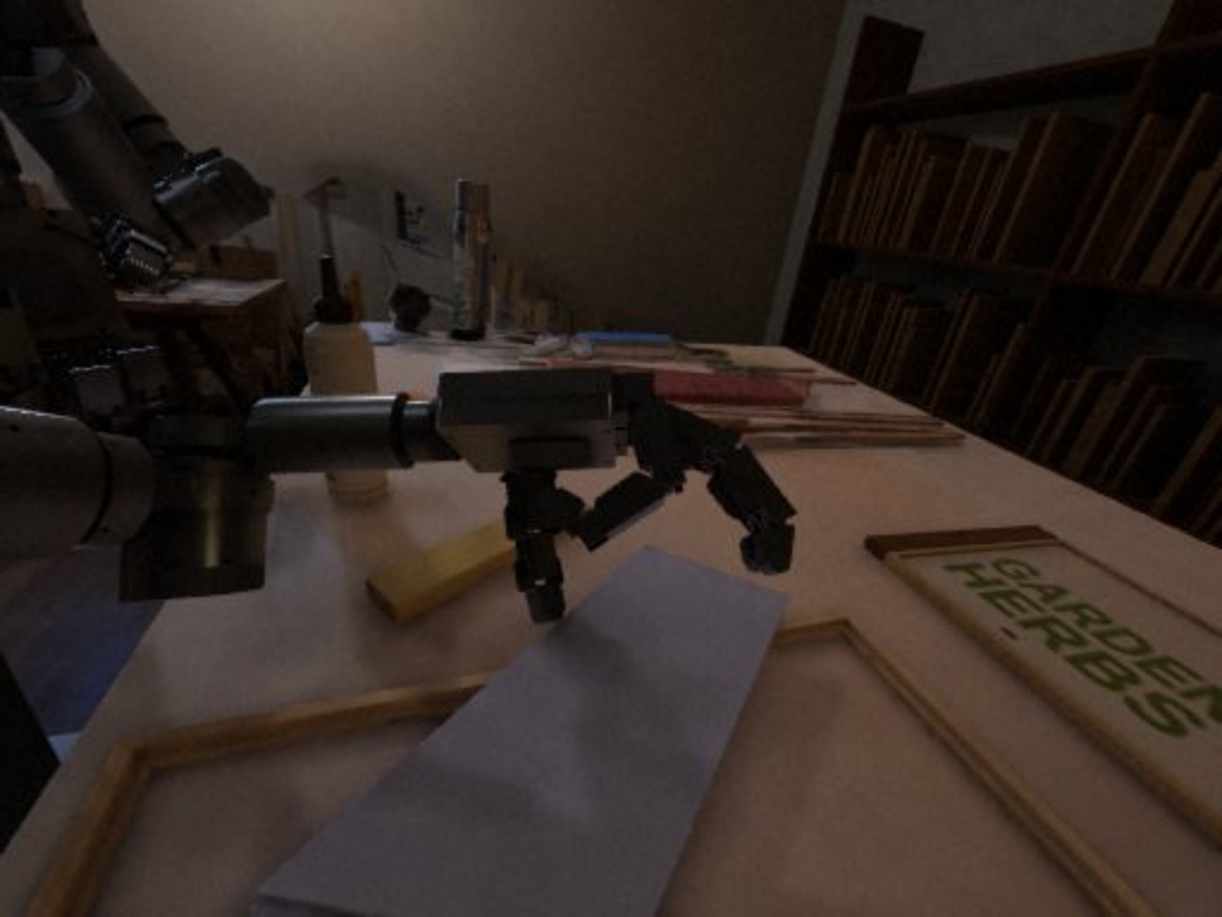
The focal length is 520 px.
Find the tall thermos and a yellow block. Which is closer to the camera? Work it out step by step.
Tall thermos: at (468, 244), depth ≈ 107.5 cm
Yellow block: at (485, 548), depth ≈ 47.6 cm
Comparison: 47.6 < 107.5
Closer to the camera: yellow block
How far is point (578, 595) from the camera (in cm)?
46.4
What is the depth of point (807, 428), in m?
0.876
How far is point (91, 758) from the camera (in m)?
0.295
